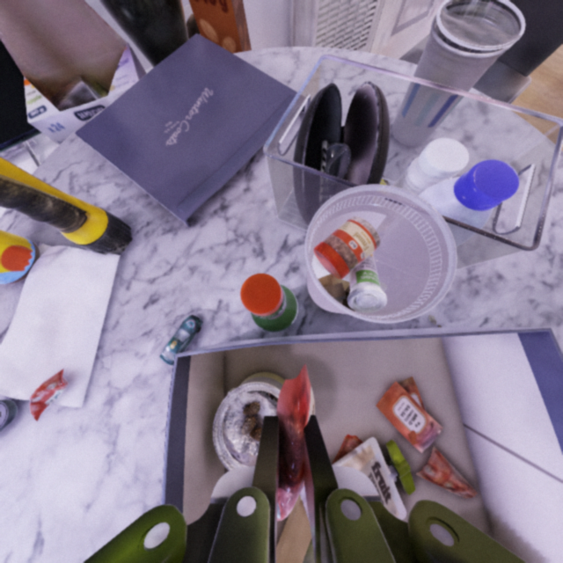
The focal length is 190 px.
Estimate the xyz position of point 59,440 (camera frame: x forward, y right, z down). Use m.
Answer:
(0.252, -0.300, 0.215)

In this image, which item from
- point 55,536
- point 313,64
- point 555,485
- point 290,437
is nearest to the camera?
point 290,437

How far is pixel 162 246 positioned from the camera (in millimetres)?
310

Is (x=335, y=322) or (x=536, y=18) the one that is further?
(x=536, y=18)

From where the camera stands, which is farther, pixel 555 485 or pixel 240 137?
pixel 240 137

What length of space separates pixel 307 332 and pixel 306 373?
0.17 meters

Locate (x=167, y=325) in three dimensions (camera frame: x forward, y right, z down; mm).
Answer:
(280, -171, 65)

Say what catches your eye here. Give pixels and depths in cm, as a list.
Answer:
- red brown packet (404, 420): 22.7 cm
- dark blue box lid (223, 99): 34.2 cm
- white paper towel (70, 288): 29.6 cm

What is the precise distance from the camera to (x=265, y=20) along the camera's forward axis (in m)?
0.77

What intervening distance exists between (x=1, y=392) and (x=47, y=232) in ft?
0.82

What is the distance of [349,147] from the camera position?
263mm

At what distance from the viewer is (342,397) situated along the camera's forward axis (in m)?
0.24

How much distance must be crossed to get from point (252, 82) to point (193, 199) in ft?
0.85

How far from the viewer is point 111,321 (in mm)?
285

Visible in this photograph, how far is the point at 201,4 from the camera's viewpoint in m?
0.40

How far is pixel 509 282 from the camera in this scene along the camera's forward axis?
0.886 feet

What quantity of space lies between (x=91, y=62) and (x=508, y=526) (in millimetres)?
1048

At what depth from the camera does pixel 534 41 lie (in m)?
0.66
